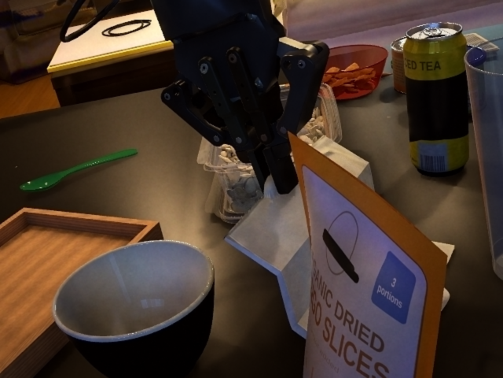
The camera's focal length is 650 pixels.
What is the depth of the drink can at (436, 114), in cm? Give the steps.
Actual size: about 15.1 cm
Opposite edges: (434, 23), (438, 177)
Size in the image = sqrt((438 - 434)^2 + (177 - 23)^2) = 154 px
Distance from the camera = focal length * actual size / size in the image = 650 * 15.1 / 154 = 63.7 cm
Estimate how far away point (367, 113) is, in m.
0.843
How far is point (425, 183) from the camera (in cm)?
65.3
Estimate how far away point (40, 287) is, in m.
0.590
